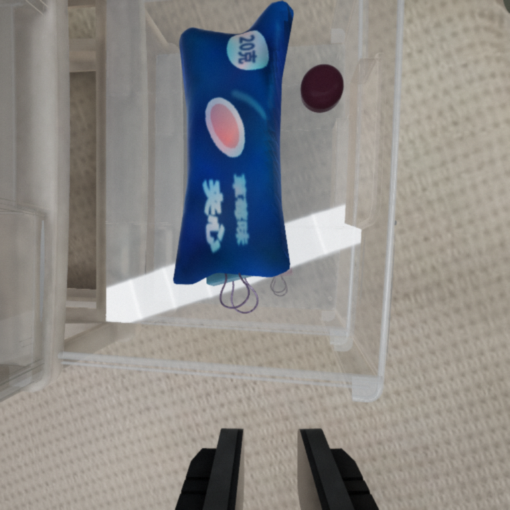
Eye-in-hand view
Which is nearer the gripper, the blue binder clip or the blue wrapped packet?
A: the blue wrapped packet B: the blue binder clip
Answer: B
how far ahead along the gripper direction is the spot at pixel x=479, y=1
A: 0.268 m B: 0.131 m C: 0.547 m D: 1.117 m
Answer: B
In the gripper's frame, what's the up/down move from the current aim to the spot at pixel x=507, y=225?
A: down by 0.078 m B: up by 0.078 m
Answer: B
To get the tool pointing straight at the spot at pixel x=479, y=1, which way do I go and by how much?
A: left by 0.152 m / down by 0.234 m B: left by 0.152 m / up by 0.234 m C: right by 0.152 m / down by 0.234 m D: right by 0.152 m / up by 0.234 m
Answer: D
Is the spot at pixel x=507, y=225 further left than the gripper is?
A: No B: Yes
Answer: A
